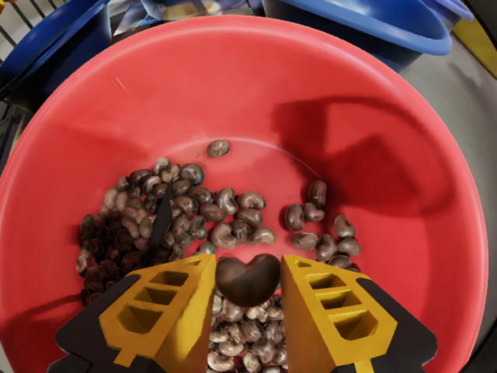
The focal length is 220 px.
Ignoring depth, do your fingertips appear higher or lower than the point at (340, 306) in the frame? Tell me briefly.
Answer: The fingertips are higher in the frame.
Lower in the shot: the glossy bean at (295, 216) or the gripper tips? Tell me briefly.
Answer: In the shot, the gripper tips appear lower than the glossy bean at (295, 216).
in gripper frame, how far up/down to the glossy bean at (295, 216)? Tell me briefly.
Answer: You'd move 65 mm down.
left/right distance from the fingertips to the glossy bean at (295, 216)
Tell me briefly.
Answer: Estimate: 52 mm right.
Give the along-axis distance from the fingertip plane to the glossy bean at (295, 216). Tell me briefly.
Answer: Close to 137 mm.
